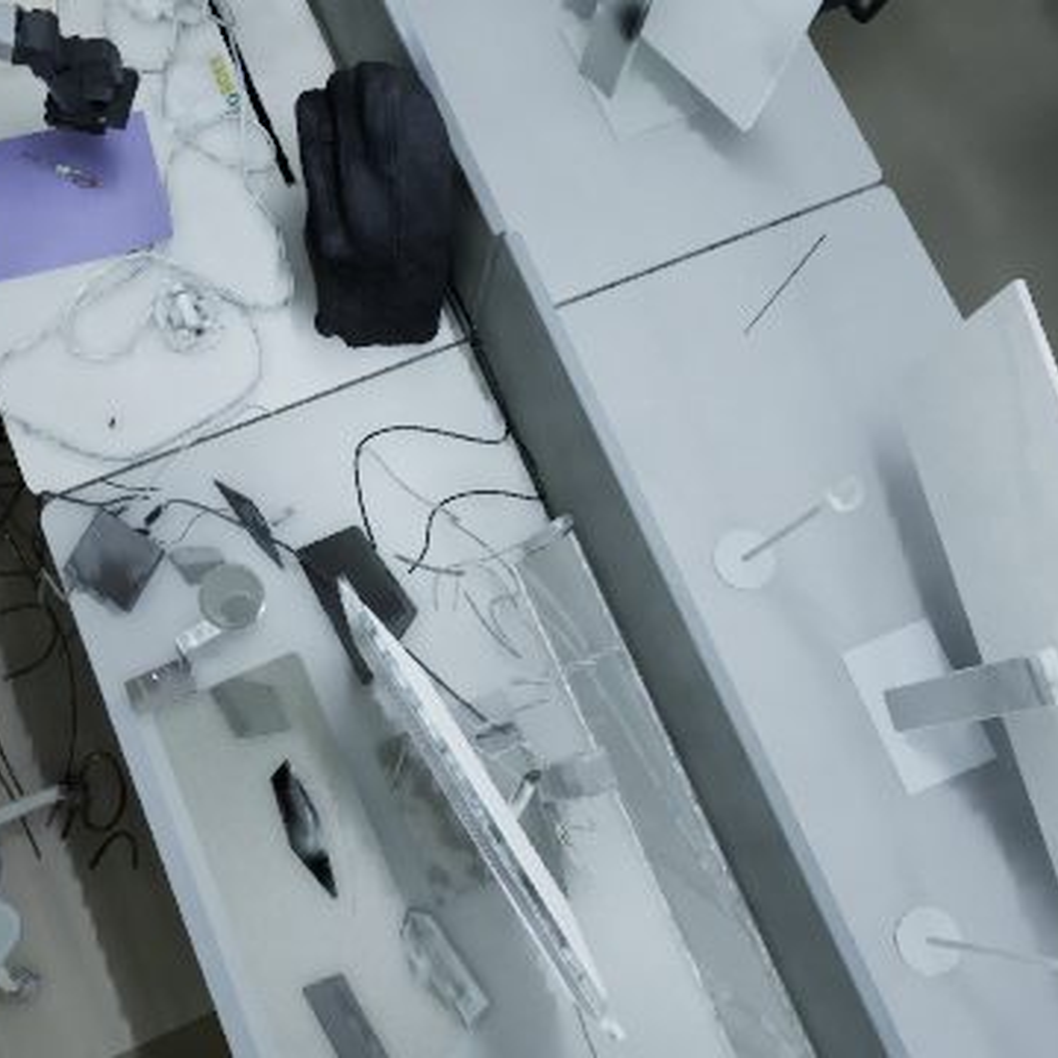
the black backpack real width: 0.22 meters
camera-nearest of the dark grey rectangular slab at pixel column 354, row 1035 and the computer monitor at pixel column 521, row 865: The computer monitor
